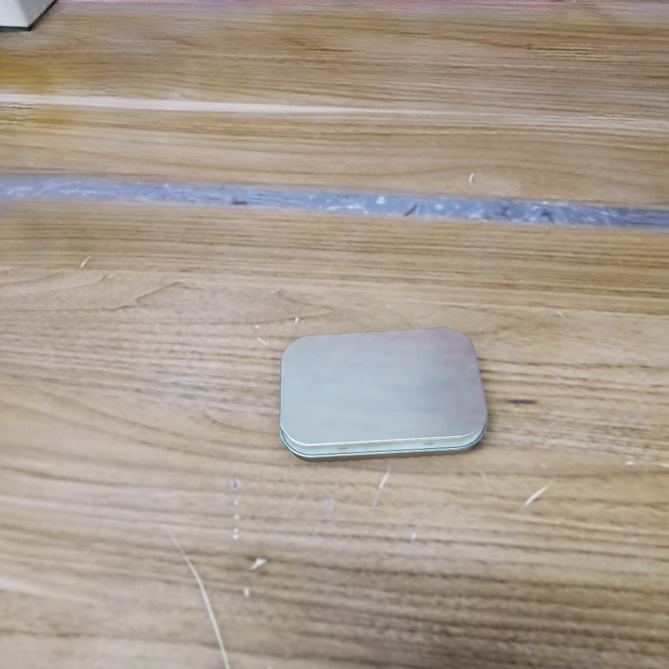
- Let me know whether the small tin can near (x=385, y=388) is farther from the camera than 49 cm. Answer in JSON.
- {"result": false}
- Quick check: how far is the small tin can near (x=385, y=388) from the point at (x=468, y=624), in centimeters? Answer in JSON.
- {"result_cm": 10.4}
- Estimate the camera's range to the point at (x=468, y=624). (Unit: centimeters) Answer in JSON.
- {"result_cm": 22.6}
